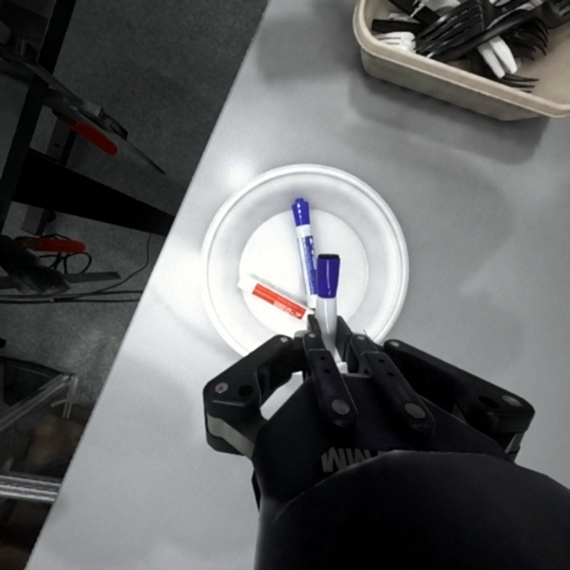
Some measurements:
Operator: Let me check the distance from the black plastic fork at pixel x=536, y=31 to the red marker at pixel x=252, y=284.
[a] 0.369 meters [b] 0.908 meters [c] 0.236 meters [d] 0.579 meters
Robot: a
Operator: In this picture, how far from the camera is the point at x=427, y=442?
[a] 0.037 meters [b] 0.063 meters [c] 0.013 meters [d] 0.022 meters
Robot: b
Operator: I need to know if the white plastic utensil at pixel x=495, y=46 is closer than 0.09 meters to the camera.
[a] Yes [b] No
Robot: b
Operator: Now find how far the point at x=452, y=15 is from the white plastic utensil at pixel x=495, y=46.
[a] 0.113 meters [b] 0.027 meters [c] 0.056 meters
Robot: c
